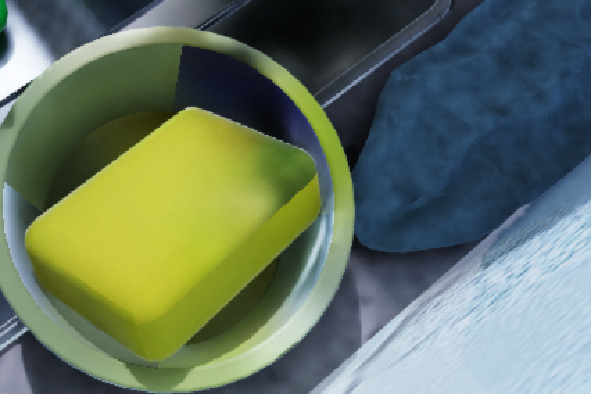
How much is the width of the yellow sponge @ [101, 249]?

0.061 m

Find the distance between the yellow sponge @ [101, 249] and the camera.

0.185 m

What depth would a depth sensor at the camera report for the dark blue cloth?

0.239 m

